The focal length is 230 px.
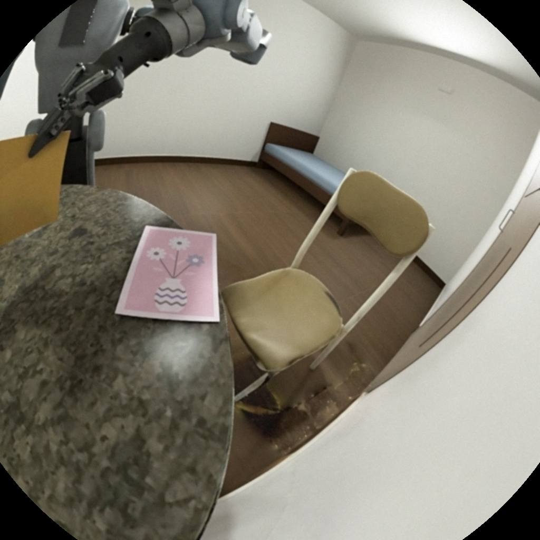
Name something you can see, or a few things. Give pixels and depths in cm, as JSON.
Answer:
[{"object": "chair", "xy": [282, 298], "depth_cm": 77.2}, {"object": "pink flower card", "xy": [160, 264], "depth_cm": 30.1}]

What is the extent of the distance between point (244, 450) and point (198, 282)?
2.638 feet

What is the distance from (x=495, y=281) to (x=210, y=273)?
0.806 m

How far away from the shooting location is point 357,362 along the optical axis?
1205 millimetres

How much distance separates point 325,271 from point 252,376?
1087 millimetres

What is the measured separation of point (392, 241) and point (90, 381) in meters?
0.749

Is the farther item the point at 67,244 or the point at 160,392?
the point at 67,244

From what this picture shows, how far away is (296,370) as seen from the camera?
1.064 m

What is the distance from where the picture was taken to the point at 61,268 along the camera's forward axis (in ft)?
0.755

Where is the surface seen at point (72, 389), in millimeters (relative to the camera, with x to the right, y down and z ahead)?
(-193, 117, 141)

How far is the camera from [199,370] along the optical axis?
214 mm

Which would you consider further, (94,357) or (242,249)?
(242,249)

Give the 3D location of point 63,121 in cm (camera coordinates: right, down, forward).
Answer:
(-21.2, -15.2, 12.8)

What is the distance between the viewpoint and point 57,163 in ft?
0.545

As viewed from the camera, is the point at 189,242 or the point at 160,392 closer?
the point at 160,392

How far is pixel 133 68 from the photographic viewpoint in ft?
0.495

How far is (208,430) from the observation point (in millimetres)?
171

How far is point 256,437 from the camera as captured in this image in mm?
760
